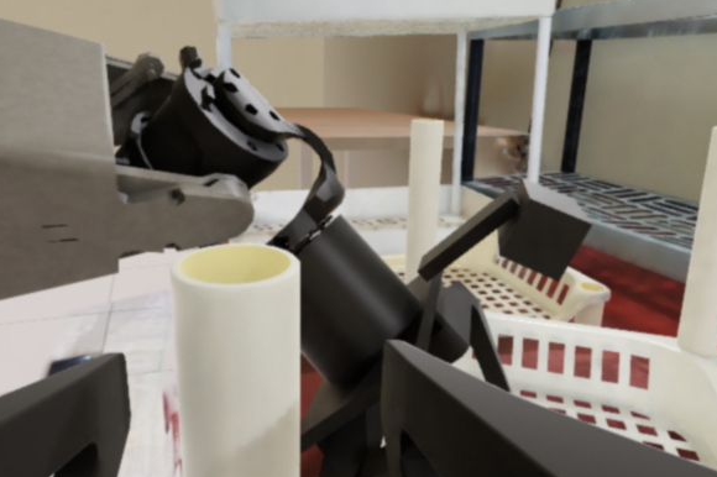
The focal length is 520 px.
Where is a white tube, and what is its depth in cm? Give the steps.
Position in the image: (237, 419)
Endpoints: (178, 396), (300, 396)
Apparent size = 300 - 178 = 122 px
Actual size ≈ 1.9 cm
Depth = focal length * actual size / apparent size = 520 * 1.9 / 122 = 8.1 cm
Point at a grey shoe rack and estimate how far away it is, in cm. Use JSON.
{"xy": [661, 15], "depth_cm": 46.9}
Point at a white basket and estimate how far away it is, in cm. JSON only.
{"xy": [710, 415], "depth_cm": 28.4}
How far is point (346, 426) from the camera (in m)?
0.217
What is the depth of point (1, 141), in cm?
17.0
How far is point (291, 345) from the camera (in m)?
0.078
